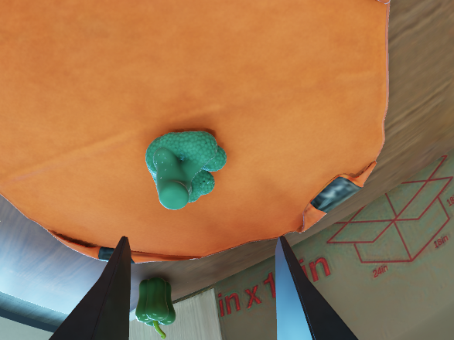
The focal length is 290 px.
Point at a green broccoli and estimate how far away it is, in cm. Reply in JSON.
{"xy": [186, 179], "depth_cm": 16.1}
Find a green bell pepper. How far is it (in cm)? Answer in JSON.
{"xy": [156, 296], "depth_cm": 31.8}
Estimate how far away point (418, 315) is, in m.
0.192
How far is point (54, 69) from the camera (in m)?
0.140
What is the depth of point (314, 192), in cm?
23.9
